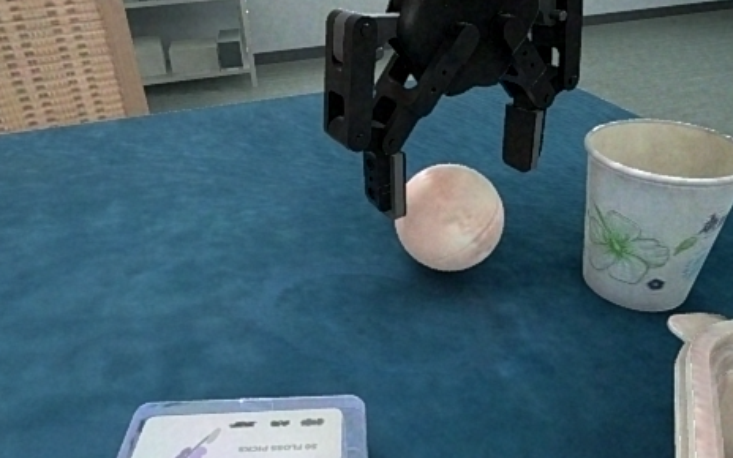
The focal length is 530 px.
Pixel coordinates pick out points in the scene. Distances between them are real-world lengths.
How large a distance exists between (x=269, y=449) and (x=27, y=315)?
0.194 meters

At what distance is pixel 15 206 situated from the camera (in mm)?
408

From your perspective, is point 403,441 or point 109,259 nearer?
point 403,441

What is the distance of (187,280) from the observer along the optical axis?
0.322 meters

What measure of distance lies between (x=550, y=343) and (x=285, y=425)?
14.0 centimetres

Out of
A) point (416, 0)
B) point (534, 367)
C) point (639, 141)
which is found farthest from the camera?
point (639, 141)

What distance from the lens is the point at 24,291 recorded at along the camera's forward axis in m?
0.318

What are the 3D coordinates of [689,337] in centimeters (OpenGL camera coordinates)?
(11.5, -3.8, -19.7)

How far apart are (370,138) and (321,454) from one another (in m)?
0.129

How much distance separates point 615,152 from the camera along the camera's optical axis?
29.8 cm

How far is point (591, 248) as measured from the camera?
0.289m

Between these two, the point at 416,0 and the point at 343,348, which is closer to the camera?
the point at 416,0

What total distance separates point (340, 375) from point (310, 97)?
0.411 meters

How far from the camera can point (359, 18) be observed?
0.687 feet

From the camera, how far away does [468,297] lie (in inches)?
11.82

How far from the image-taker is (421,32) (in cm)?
22.9

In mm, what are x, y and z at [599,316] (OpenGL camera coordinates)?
(120, -44, -284)
